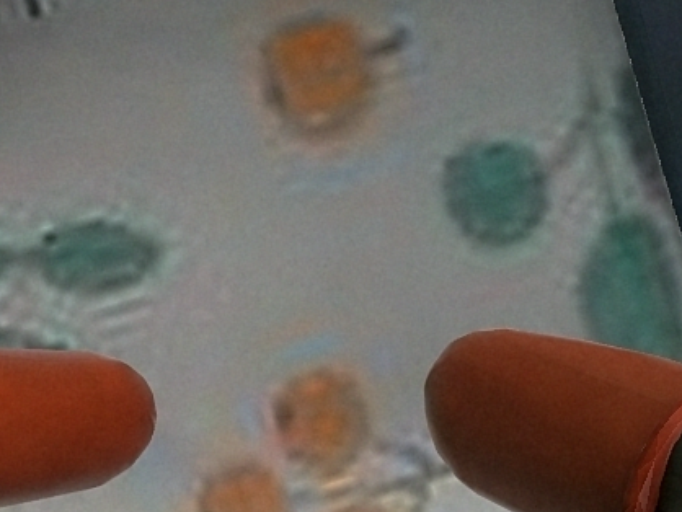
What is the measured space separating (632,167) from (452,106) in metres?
0.039

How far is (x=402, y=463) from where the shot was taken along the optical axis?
8.26 inches

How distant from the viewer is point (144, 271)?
20.7cm

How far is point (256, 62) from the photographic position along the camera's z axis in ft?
0.694

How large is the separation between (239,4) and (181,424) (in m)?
0.086

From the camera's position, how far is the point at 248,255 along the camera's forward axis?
209 millimetres

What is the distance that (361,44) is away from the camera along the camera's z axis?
214mm

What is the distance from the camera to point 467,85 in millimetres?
215

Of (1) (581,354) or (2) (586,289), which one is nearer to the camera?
(1) (581,354)

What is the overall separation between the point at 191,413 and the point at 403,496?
0.047 meters

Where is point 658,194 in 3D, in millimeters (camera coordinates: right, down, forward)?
(65, -12, 217)

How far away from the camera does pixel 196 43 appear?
211mm

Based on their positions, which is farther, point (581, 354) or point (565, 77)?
point (565, 77)

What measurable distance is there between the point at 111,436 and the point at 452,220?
119 mm

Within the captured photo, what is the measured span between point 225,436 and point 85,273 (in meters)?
0.043

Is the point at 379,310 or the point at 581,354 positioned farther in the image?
the point at 379,310

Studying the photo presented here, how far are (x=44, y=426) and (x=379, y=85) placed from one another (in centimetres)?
13.0

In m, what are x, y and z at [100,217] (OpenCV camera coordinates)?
(-0.048, -0.008, 0.207)

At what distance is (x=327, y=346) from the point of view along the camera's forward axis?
0.688ft

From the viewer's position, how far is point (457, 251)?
213 millimetres

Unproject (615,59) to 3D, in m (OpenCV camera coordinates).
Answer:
(0.056, -0.040, 0.218)
